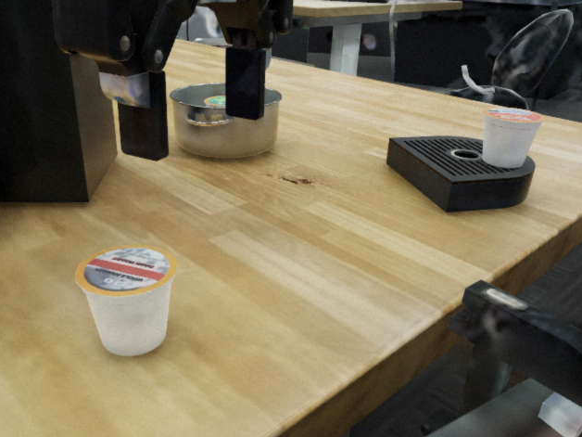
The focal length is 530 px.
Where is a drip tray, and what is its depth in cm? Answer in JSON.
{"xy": [435, 167], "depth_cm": 45.9}
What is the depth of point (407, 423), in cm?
118.8
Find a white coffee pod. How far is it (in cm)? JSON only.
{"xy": [508, 129], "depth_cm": 44.3}
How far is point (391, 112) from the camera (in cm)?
74.4
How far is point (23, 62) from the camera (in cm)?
38.7
